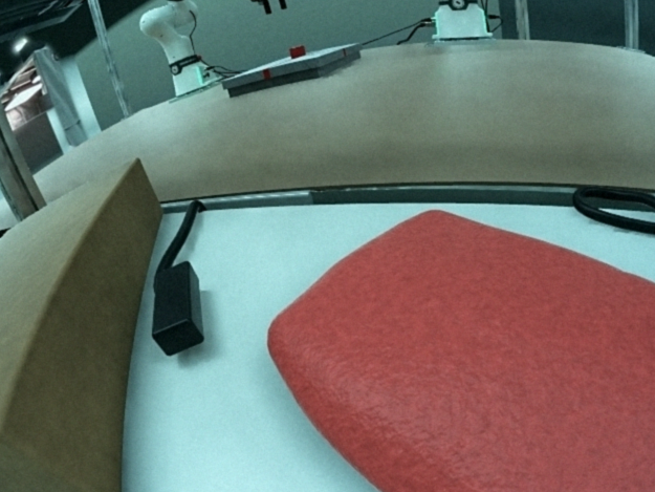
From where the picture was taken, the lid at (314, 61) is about 59.0 cm away.
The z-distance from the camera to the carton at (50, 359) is 7.0 cm.
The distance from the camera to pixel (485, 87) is 33.0 cm.
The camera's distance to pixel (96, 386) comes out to 8.6 cm.
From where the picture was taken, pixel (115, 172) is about 18.9 cm away.
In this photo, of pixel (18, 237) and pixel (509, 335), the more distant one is pixel (18, 237).
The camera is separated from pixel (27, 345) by 6.4 cm.
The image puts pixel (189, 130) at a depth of 48.3 cm.
